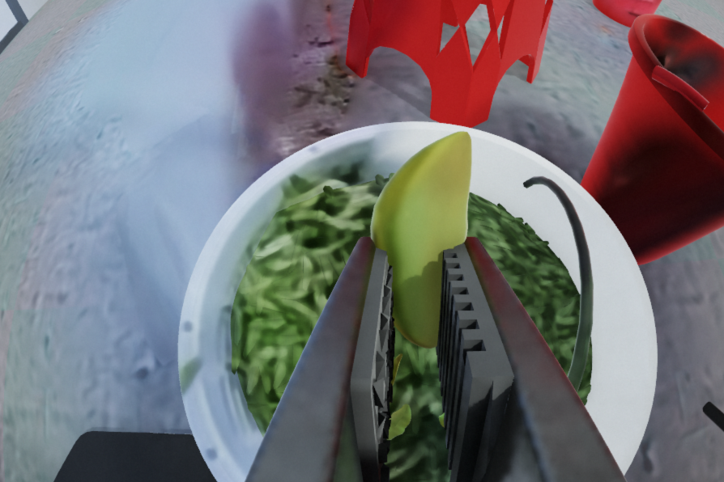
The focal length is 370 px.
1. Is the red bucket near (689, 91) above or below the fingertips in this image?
The red bucket near (689, 91) appears above the fingertips in the image.
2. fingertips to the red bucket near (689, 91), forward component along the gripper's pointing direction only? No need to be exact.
0.23 metres along the approach axis.
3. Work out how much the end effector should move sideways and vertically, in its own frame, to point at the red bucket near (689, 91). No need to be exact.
In the tool frame, pointing the fingers straight at the red bucket near (689, 91) calls for a shift of 0.26 metres to the right and 0.08 metres up.
